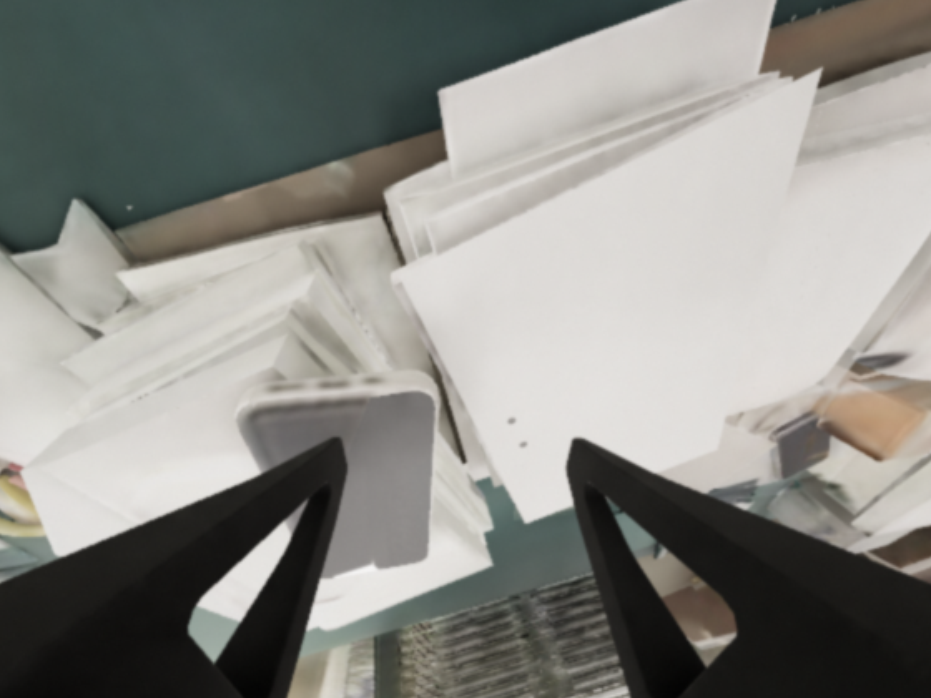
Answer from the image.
(1) How far in front of the end effector tip, along its axis, is the white sheet at (634, 321)? Measure in centimeters. Leave out the unit.
Solution: 8.4
(2) left or right to line up w/ the white sheet at (634, 321)?
Solution: right
(3) how much to nudge the hand left or right for point (660, 442)
Measure in centimeters. Leave out the unit. Positive means right.
Solution: 15.9
(4) Distance from the end of the fingers to point (456, 261), please. Measure in centimeters. Leave out the unit.
Solution: 8.0
(5) Camera distance of point (660, 442)? Measure in centimeters. Leave out the unit.
Solution: 24.3
